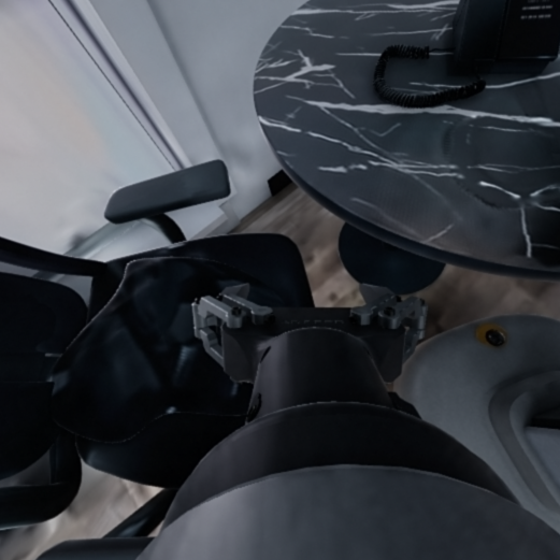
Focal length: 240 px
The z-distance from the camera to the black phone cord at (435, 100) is 31 centimeters.
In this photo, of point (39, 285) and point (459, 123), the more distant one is point (39, 285).
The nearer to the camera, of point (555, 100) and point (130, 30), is point (555, 100).
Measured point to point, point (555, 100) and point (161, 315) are 74 centimeters apart.
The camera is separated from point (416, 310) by 14 centimeters.
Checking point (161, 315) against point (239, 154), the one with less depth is point (161, 315).
